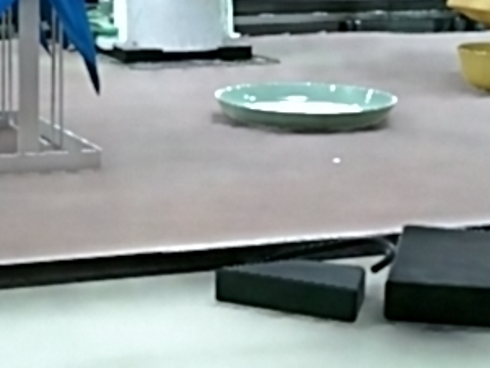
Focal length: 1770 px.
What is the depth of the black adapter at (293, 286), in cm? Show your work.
Actual size ~ 9.4 cm
Edge pixels: (214, 279), (364, 294)
Size in pixels = sqrt((364 - 214)**2 + (294 - 279)**2) = 151 px
Depth = focal length * actual size / size in pixels = 1770 * 9.4 / 151 = 110.2 cm
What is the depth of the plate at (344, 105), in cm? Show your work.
Actual size ~ 17.2 cm
Edge pixels: (221, 106), (393, 106)
Size in pixels = 393 - 221 = 172 px
Depth = focal length * actual size / size in pixels = 1770 * 17.2 / 172 = 177.0 cm
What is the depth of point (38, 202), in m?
1.403
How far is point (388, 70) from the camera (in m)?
2.182
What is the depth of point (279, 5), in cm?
315.0
